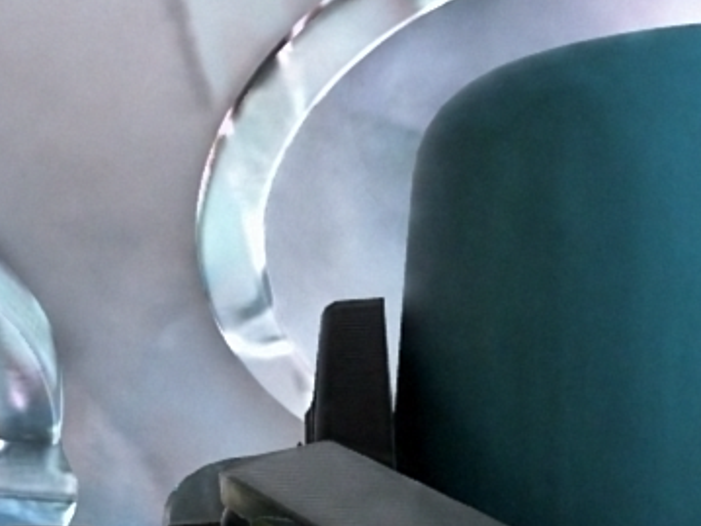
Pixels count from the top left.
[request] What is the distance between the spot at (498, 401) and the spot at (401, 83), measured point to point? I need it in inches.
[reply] About 9.2 in
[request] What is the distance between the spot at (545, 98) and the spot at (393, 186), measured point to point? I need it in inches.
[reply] About 9.4 in
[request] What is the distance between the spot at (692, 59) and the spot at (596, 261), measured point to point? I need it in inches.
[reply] About 0.7 in
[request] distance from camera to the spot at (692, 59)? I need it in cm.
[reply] About 13.3 cm
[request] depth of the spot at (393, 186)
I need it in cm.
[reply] About 37.6 cm
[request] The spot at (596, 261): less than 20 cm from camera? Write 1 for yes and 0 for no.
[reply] 1
